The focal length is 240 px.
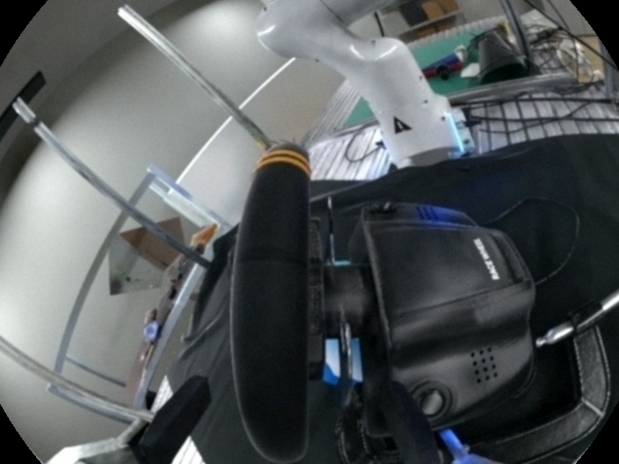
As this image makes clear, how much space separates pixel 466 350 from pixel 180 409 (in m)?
0.182

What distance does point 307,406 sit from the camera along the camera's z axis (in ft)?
0.285

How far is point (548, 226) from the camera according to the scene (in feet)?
0.674

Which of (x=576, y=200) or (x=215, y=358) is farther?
(x=215, y=358)

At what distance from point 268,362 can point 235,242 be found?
0.778 metres

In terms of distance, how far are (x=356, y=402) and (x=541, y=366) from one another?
208mm

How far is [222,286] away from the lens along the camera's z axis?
0.688m

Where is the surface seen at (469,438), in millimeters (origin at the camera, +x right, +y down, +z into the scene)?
(169, 216, 148)

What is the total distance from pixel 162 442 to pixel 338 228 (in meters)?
0.457

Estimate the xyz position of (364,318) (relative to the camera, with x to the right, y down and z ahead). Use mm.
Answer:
(44, 69, 181)

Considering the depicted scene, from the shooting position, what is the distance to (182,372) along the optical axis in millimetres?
579

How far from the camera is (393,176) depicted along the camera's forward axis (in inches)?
16.74

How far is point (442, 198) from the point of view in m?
0.357

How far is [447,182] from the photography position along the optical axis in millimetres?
361

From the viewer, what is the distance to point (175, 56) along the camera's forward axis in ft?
1.815

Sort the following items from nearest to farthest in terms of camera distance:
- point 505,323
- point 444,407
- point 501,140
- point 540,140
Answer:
1. point 444,407
2. point 505,323
3. point 540,140
4. point 501,140

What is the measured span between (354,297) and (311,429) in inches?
9.71

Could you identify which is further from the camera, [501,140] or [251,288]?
[501,140]

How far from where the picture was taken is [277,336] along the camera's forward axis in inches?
3.15

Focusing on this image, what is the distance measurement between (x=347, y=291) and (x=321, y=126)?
0.930 metres

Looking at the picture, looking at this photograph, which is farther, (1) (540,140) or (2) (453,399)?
(1) (540,140)

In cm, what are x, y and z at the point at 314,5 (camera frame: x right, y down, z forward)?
(0.6, -28.7, 21.2)

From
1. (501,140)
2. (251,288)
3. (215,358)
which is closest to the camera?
(251,288)
